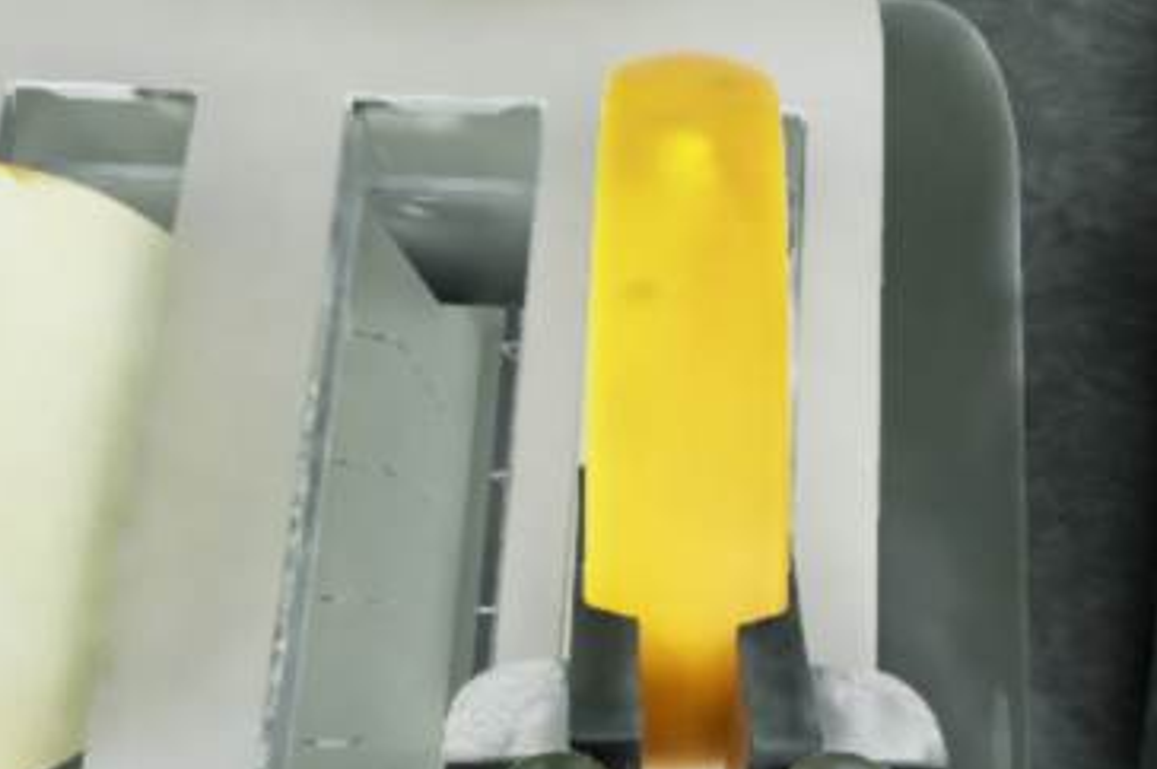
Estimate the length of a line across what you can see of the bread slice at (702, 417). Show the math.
Physical size ≈ 2.1 cm
Endpoints: (588, 417), (788, 417)
Apparent size = 788 − 588 = 200 px
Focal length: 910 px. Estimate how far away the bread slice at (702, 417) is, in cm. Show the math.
Distance = focal length × physical size ÷ apparent size = 910 × 2.1 ÷ 200 = 9.6 cm
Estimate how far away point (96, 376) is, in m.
0.158
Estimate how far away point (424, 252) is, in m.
0.216
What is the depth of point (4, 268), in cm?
13.5
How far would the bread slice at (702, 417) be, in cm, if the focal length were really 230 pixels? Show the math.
Distance = focal length × physical size ÷ apparent size = 230 × 2.1 ÷ 200 = 2.4 cm
